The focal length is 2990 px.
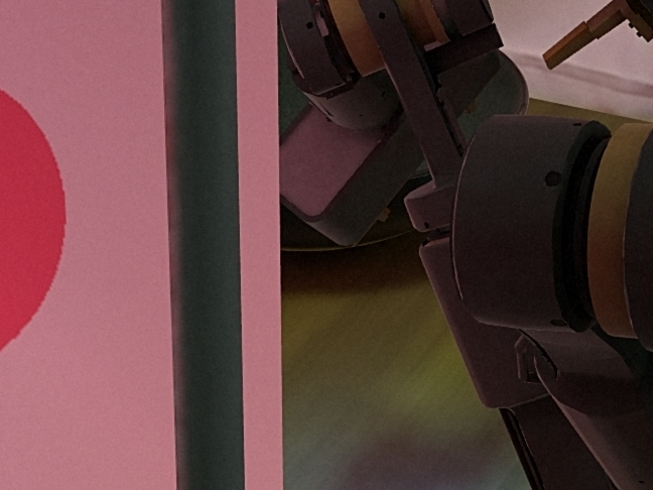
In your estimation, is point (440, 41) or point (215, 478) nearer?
point (215, 478)

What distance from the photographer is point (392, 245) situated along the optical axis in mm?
2005

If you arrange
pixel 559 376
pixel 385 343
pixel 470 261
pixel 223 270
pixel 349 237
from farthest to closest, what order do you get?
pixel 385 343 → pixel 349 237 → pixel 559 376 → pixel 470 261 → pixel 223 270

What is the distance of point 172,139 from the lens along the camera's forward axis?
0.97 meters

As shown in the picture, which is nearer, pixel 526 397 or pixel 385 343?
pixel 526 397

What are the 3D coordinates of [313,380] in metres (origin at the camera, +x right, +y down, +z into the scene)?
(-0.008, 0.084, 1.846)

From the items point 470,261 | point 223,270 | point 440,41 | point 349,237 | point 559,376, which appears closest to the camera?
point 223,270

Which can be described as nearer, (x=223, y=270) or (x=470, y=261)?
(x=223, y=270)

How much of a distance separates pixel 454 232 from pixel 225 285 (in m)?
0.19

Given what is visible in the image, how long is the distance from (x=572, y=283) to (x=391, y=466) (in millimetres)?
605

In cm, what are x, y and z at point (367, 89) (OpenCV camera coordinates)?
(2.1, -7.9, 151.8)

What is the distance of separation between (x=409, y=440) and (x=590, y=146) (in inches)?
23.72

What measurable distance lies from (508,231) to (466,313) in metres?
0.31

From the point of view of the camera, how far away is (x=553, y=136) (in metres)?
1.16

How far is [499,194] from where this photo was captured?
115.5 cm

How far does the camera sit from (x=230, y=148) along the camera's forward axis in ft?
3.21

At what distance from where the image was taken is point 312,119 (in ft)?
5.26

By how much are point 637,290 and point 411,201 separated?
34.2 cm

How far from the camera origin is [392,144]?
63.07 inches

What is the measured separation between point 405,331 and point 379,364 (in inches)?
1.80

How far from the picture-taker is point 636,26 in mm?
1883

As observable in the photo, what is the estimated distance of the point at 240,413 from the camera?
1026 mm

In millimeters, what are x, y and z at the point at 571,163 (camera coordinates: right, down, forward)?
(95, -31, 1155)
